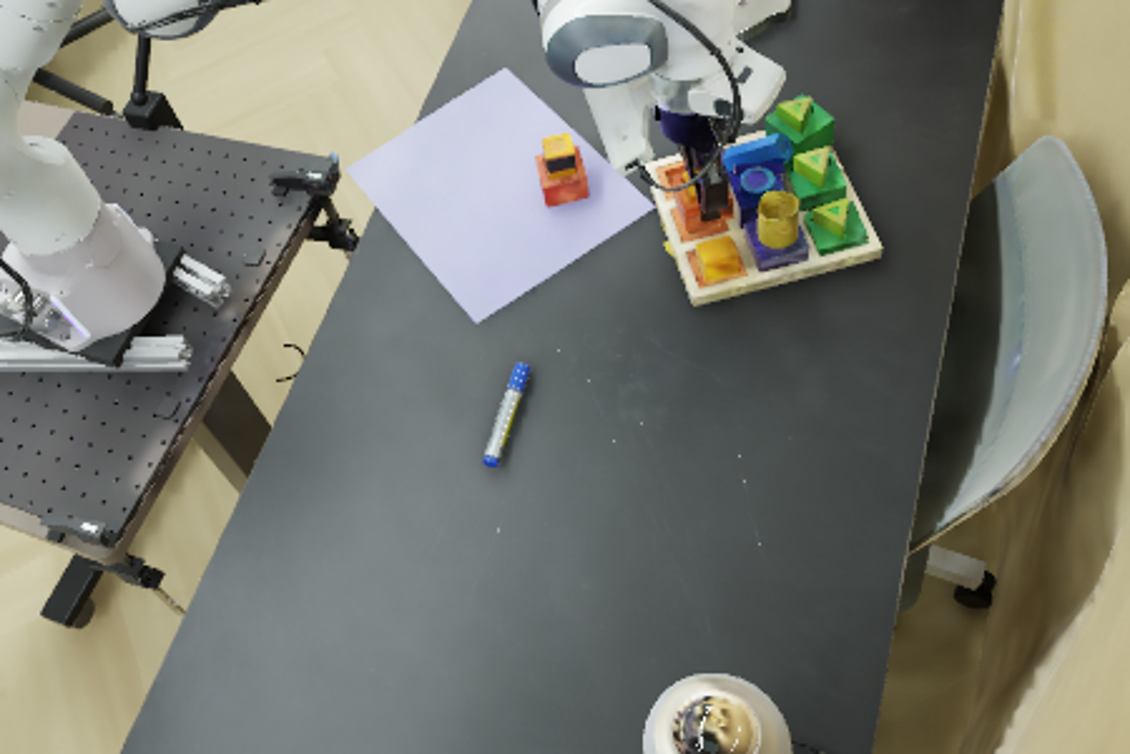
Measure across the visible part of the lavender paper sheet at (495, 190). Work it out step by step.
True size ≈ 25.9 cm
Edge pixels: (411, 246), (579, 136)
Apparent size = sqrt((579 - 411)^2 + (246 - 136)^2) = 201 px
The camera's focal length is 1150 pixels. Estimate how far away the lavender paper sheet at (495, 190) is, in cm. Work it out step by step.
Depth = focal length * true size / apparent size = 1150 * 25.9 / 201 = 148.2 cm
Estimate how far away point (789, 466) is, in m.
1.17
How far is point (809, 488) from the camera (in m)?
1.15
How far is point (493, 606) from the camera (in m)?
1.16
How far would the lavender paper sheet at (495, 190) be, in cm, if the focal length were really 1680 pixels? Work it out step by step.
Depth = focal length * true size / apparent size = 1680 * 25.9 / 201 = 216.5 cm
